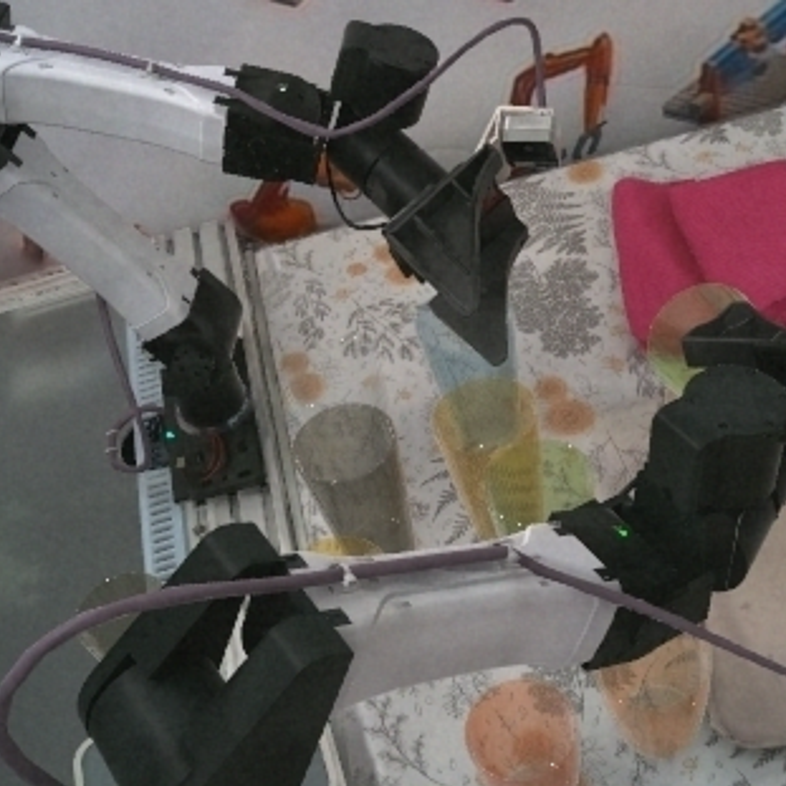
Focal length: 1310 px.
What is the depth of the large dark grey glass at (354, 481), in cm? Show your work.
Real size: about 7.6 cm
Endpoints: (308, 491), (404, 472)
Size in pixels = sqrt((404 - 308)^2 + (491 - 472)^2) = 98 px
Distance = focal length * real size / size in pixels = 1310 * 7.6 / 98 = 101.6 cm
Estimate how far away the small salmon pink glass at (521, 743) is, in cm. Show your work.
Real size: about 8.0 cm
Endpoints: (465, 743), (578, 743)
Size in pixels = 578 - 465 = 113 px
Distance = focal length * real size / size in pixels = 1310 * 8.0 / 113 = 92.7 cm
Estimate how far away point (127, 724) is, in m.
0.563
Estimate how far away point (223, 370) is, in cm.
116.7
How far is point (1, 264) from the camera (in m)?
1.461
